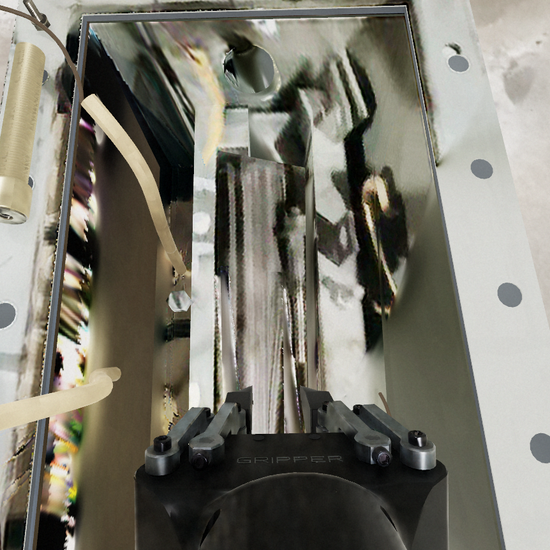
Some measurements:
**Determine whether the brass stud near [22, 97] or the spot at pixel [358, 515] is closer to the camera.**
The spot at pixel [358, 515].

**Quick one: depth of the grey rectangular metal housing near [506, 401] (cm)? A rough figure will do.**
Approx. 20 centimeters.

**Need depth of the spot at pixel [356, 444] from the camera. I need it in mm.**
Approx. 113 millimeters.

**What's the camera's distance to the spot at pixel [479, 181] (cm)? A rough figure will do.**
Approx. 23 centimeters.

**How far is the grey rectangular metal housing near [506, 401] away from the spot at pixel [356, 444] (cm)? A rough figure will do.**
Approx. 13 centimeters.

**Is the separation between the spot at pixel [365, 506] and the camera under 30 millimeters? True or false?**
False.

